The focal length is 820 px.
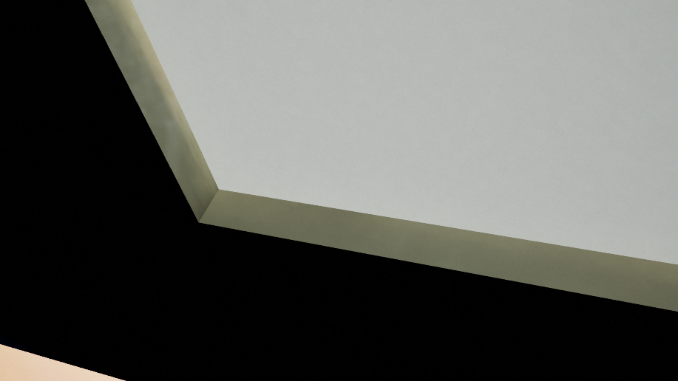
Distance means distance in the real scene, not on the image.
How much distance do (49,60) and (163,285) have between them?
54.4 cm

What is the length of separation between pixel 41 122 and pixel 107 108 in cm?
16.0

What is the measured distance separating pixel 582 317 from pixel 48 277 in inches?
43.51

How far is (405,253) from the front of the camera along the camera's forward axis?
1.171 m

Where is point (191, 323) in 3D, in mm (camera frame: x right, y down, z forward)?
(-289, 261, 1607)

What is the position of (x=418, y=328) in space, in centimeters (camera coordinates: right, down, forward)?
(12.4, 21.7, 129.3)

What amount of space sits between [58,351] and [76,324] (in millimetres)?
237

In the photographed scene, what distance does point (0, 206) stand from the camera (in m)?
1.530

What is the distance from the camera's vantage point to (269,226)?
4.138 feet

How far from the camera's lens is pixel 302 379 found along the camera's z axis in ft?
5.283

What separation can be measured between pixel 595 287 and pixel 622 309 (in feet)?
0.139

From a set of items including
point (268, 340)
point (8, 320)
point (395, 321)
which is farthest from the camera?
point (8, 320)

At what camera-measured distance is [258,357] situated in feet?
5.270

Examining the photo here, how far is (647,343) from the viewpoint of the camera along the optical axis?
1097 millimetres

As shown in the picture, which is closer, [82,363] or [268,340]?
[268,340]

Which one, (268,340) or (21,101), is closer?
(21,101)

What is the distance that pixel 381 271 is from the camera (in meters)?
1.206

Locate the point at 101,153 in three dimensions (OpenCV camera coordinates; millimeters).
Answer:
(-362, -57, 1250)

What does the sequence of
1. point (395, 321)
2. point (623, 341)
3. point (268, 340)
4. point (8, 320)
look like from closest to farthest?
1. point (623, 341)
2. point (395, 321)
3. point (268, 340)
4. point (8, 320)

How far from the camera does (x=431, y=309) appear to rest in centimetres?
123.3

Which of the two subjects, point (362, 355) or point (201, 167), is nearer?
point (201, 167)

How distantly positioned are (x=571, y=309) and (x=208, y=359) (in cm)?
86.5

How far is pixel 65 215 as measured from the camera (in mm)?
1456
